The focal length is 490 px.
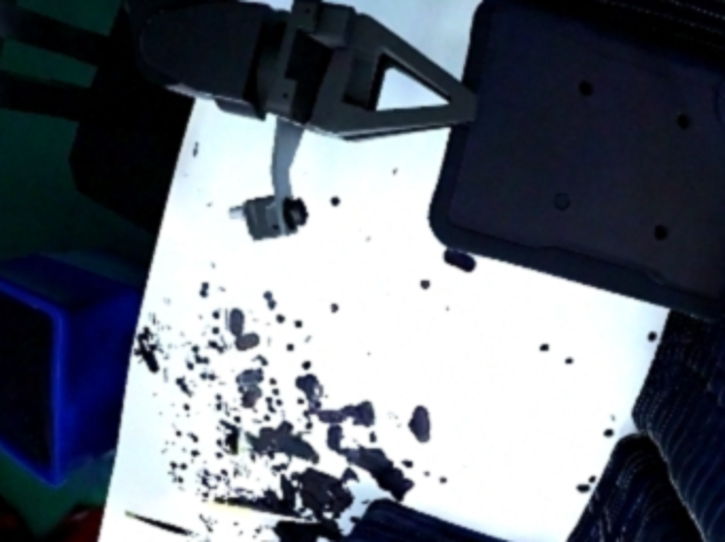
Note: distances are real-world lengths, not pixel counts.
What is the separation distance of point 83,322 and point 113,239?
535 mm

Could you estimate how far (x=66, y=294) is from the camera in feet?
3.001

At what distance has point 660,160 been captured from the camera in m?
0.242

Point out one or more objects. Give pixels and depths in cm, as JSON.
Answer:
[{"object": "dark rectangular container", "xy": [498, 181], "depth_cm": 26.0}]

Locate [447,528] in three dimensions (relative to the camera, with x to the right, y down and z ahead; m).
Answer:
(0.091, 0.257, 0.448)

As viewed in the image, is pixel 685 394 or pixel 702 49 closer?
pixel 702 49

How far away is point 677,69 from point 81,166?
1207mm

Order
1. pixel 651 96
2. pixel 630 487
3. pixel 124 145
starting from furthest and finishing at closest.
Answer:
pixel 124 145, pixel 630 487, pixel 651 96

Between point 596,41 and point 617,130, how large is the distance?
0.169 ft

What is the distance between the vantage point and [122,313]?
1.019 metres

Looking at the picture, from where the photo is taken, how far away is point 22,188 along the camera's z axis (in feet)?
4.693

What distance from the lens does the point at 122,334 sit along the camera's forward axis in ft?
3.404

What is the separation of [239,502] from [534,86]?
0.509 metres

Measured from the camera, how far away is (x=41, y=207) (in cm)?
141.6

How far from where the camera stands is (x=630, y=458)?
375mm

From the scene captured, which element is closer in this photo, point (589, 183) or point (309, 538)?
point (589, 183)

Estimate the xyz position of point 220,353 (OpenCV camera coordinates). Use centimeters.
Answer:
(-14.4, 8.8, 49.1)

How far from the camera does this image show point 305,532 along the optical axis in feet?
1.645
